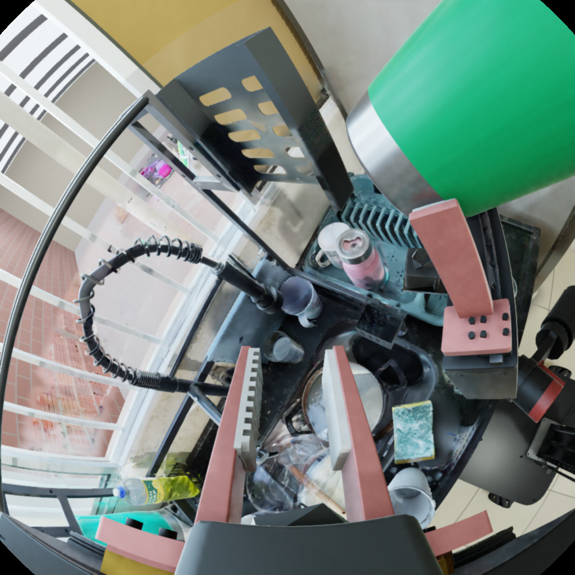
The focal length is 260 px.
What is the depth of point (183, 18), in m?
0.251
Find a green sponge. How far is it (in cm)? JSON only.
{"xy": [409, 450], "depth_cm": 40.4}
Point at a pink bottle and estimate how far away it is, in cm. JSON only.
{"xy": [350, 251], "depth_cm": 49.8}
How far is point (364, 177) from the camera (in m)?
0.663
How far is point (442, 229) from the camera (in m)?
0.081
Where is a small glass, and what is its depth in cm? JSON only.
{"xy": [293, 352], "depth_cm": 55.7}
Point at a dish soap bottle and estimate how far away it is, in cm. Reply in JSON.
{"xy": [165, 489], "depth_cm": 39.4}
